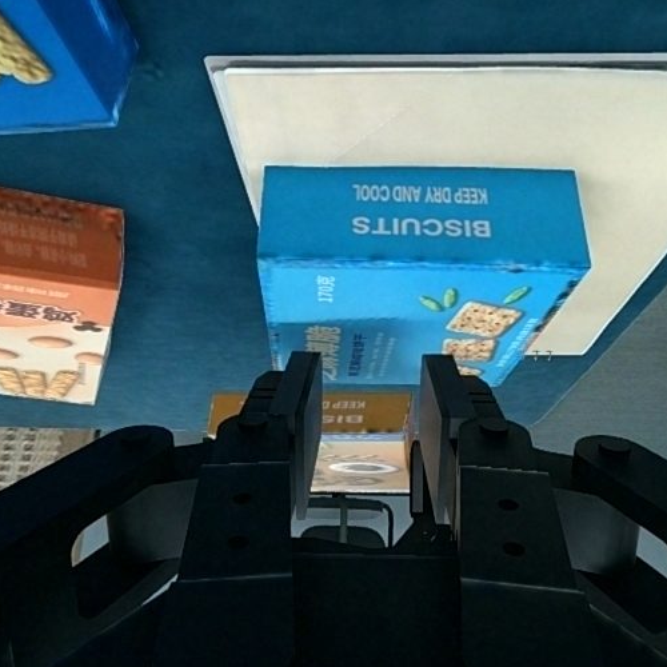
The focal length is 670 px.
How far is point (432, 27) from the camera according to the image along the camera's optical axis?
0.225 meters

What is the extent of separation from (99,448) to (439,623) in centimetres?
6.1

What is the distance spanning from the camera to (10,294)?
1.097 feet

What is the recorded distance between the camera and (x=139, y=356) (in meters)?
0.548

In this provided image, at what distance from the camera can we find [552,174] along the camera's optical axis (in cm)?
28.6

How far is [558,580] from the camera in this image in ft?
0.231

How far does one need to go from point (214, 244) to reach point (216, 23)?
0.157 m

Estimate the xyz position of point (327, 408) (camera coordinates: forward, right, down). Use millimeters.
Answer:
(294, -3, 33)

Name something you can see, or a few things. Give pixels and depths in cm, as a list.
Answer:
- light blue cookie box (503,279): 28.1 cm
- cream rectangular slab (626,126): 25.8 cm

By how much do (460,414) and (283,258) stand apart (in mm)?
159

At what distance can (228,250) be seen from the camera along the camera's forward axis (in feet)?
1.235

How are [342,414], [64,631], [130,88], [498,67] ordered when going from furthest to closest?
1. [342,414]
2. [130,88]
3. [498,67]
4. [64,631]

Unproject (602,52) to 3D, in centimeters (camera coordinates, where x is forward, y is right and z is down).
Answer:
(23.2, 9.5, -9.9)

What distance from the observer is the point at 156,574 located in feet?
0.365

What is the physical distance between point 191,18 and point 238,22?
0.051 feet

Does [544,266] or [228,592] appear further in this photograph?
[544,266]

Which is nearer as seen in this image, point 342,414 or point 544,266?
point 544,266

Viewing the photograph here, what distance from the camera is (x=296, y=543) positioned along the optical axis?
0.088 m
